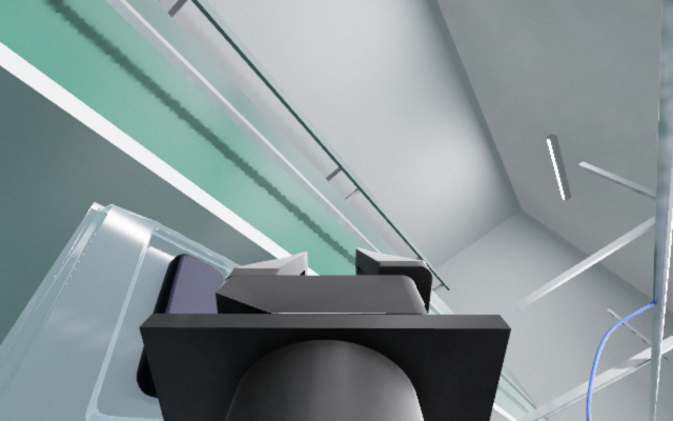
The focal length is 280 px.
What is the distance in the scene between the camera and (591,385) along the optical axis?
722mm

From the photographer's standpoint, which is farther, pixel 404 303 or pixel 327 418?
pixel 404 303

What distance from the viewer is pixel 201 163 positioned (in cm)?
44.0

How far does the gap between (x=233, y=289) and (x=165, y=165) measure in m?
0.327

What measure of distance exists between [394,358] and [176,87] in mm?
651

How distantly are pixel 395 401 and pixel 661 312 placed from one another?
129.9 cm

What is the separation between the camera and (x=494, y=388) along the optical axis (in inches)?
3.29

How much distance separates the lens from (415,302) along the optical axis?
88 millimetres

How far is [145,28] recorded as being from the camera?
592mm

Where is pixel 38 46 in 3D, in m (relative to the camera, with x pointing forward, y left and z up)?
(0.309, 0.327, 0.179)

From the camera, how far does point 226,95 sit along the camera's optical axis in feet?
2.786

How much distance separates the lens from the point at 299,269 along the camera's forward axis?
0.150m

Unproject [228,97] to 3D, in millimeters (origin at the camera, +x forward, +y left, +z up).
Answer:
(853, 327, 343)

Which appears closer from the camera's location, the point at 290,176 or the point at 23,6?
the point at 23,6

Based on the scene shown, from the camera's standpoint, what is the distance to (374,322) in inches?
3.12

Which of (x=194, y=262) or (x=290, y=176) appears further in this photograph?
(x=290, y=176)

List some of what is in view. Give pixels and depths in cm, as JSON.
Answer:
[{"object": "blue hose", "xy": [588, 396], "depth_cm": 70.3}]
